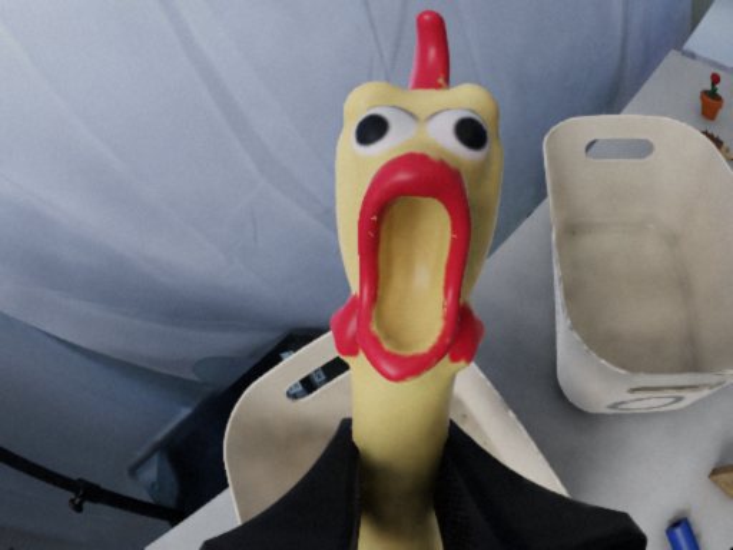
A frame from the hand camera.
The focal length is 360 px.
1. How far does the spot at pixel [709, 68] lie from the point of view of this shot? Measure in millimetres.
Approx. 426 millimetres.
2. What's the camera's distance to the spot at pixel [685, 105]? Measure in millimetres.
Approx. 403 millimetres.
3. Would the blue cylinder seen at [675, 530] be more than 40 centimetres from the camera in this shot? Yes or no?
No.
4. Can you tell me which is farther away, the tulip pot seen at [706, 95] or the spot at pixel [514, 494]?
The tulip pot seen at [706, 95].
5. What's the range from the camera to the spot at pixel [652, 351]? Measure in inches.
Approx. 10.3 inches.
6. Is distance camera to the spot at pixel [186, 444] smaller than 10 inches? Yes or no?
No.
